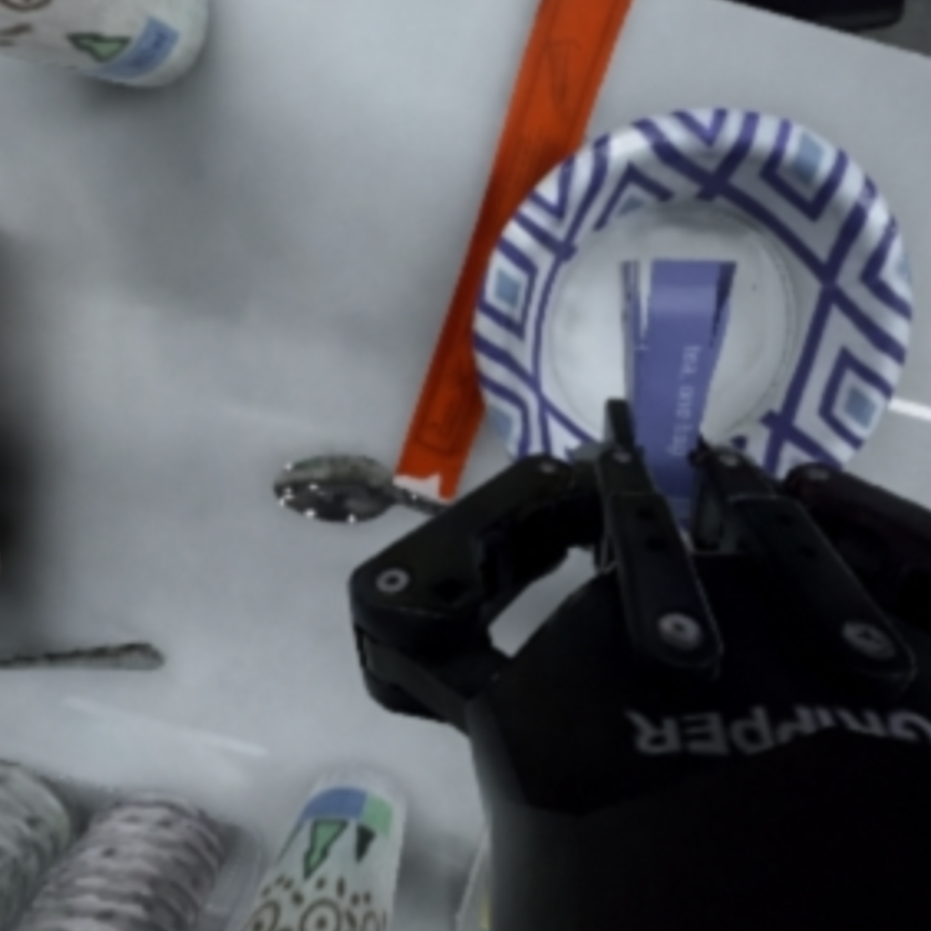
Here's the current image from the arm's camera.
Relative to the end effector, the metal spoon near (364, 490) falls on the left.
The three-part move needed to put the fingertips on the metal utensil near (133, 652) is ten inches to the left, six inches down and one inch forward.
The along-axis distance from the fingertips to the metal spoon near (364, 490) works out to two inches.
